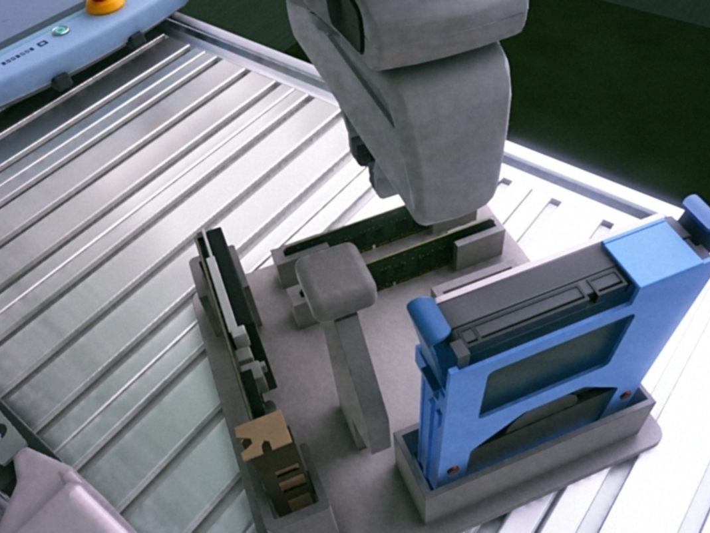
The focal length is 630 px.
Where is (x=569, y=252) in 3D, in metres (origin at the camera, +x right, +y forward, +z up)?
(0.079, 0.230, 0.005)

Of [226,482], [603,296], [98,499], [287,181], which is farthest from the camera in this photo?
[287,181]

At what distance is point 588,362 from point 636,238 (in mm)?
63

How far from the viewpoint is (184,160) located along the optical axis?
0.524 metres

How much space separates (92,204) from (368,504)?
1.064 feet

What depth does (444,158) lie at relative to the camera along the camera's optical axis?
0.254 m

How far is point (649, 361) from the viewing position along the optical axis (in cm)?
28.1

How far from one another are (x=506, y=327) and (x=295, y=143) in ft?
1.152

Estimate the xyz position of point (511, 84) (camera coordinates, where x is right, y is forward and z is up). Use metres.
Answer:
(0.447, 1.796, 0.520)

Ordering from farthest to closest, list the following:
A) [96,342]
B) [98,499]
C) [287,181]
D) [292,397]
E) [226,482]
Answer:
[287,181], [96,342], [292,397], [226,482], [98,499]

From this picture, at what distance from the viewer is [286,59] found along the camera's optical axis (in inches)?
23.96

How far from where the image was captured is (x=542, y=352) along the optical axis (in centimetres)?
23.7

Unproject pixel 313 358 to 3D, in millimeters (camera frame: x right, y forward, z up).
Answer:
(-25, 384, -56)

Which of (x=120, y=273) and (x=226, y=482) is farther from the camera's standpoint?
(x=120, y=273)

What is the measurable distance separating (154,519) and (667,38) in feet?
6.673

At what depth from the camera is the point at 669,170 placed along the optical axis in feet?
4.995

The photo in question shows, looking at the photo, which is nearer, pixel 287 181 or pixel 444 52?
pixel 444 52

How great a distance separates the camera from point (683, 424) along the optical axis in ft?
1.130

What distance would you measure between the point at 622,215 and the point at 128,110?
1.411 feet

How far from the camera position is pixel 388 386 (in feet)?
1.207

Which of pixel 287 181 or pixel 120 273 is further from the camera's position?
pixel 287 181

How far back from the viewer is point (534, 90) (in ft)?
5.805

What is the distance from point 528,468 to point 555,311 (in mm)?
129
